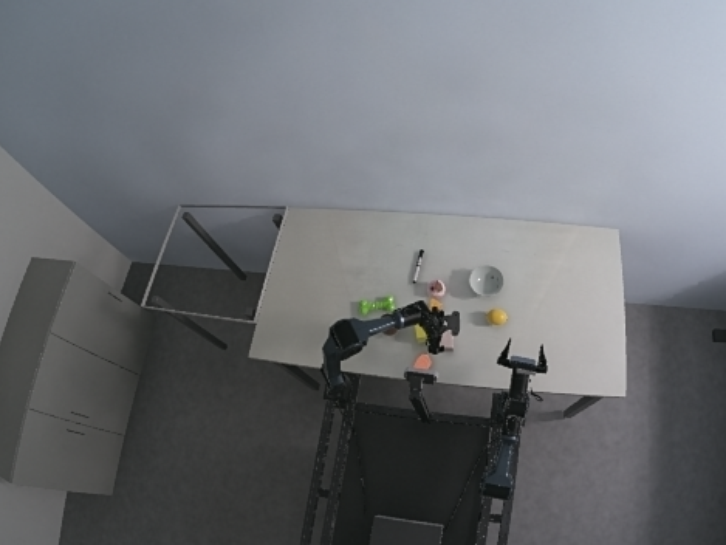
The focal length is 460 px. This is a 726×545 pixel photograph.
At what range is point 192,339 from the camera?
2698mm

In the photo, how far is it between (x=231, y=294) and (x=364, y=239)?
4.125 feet

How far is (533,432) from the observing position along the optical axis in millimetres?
2083

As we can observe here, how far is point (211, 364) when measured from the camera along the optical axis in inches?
102.28

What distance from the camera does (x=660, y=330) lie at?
2.151 metres

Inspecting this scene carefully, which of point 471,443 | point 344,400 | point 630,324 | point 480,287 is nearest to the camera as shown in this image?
point 471,443

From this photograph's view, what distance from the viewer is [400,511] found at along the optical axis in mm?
1408

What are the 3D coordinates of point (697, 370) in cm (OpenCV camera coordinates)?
(184.5, 54.0, 200.0)

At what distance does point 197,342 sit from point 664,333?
277.0 centimetres

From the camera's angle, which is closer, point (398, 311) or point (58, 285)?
point (398, 311)

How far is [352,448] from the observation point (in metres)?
1.540

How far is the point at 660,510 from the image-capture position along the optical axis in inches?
68.56

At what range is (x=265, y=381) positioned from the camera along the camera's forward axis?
2.487 m

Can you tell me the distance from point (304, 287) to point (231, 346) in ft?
3.383

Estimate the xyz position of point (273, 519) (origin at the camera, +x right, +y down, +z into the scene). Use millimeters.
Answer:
(-484, 1298, 2130)

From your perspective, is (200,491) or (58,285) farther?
(200,491)

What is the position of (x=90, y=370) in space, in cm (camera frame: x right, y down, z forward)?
(-152.2, 53.8, 218.5)

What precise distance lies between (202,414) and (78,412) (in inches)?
28.93

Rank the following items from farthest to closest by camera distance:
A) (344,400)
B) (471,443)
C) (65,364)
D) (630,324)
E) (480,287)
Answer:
1. (630,324)
2. (65,364)
3. (480,287)
4. (344,400)
5. (471,443)

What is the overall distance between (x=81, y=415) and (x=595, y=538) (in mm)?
2747

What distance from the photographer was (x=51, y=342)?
1.914 m

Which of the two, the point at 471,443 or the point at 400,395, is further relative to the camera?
the point at 400,395

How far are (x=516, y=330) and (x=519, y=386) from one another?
34.7cm
